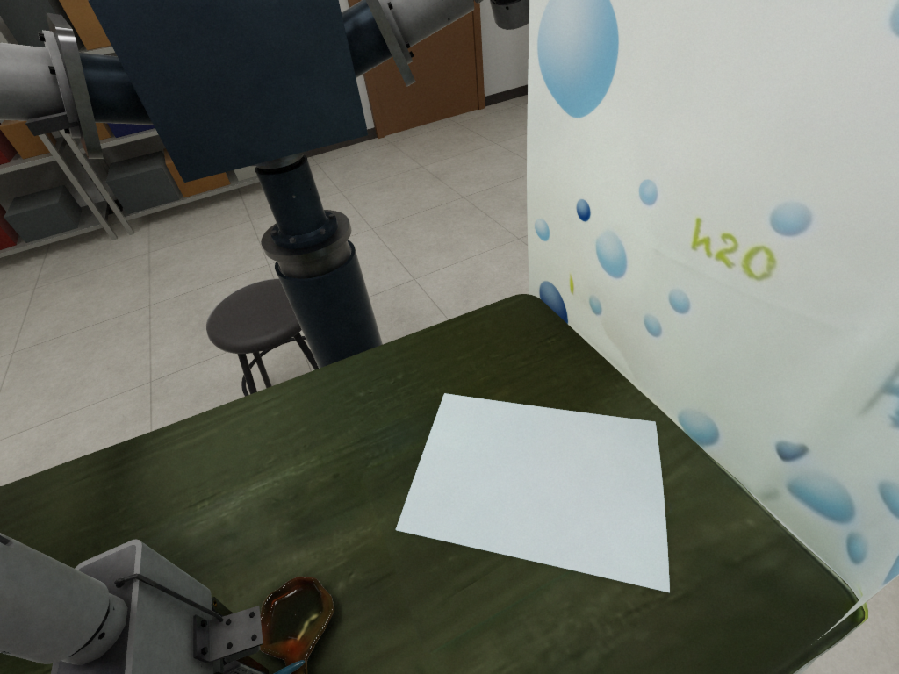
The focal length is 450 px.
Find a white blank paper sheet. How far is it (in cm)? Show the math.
Location: (557, 491)
Edge pixels: (423, 452), (664, 507)
Apparent span = √((664 − 423)² + (507 − 452)²) = 247 px
Actual span ≈ 29.7 cm
Distance from the camera = focal length × actual span / apparent span = 450 × 29.7 / 247 = 54.1 cm
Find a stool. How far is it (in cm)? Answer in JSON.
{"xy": [257, 304], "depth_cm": 136.8}
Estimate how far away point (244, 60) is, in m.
0.578
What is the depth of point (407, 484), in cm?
57.3
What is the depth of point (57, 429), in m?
1.715
